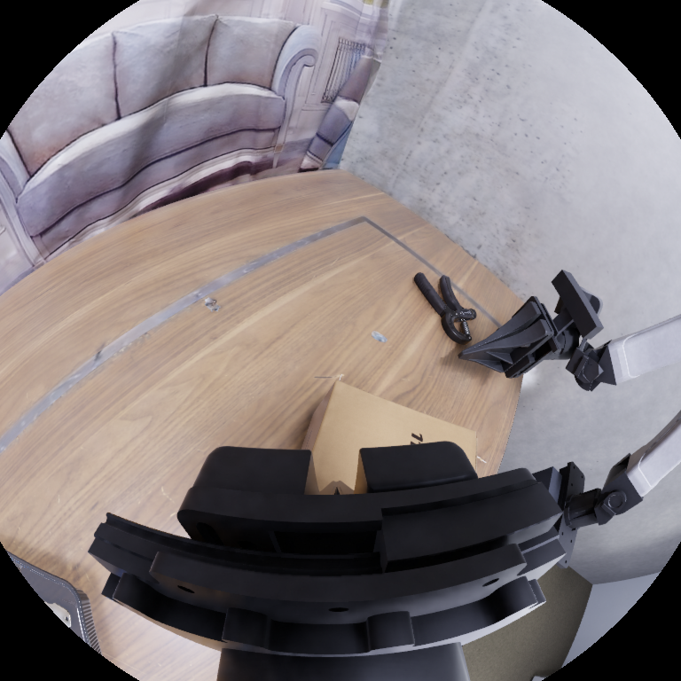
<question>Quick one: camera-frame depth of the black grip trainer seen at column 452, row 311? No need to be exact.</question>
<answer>45 cm.</answer>
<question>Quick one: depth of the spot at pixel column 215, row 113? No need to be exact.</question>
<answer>37 cm.</answer>
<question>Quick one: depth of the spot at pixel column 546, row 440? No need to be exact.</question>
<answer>79 cm.</answer>
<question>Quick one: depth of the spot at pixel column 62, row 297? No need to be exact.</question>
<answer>24 cm.</answer>
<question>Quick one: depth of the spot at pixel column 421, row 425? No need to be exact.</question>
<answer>22 cm.</answer>
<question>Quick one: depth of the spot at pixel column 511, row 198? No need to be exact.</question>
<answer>54 cm.</answer>
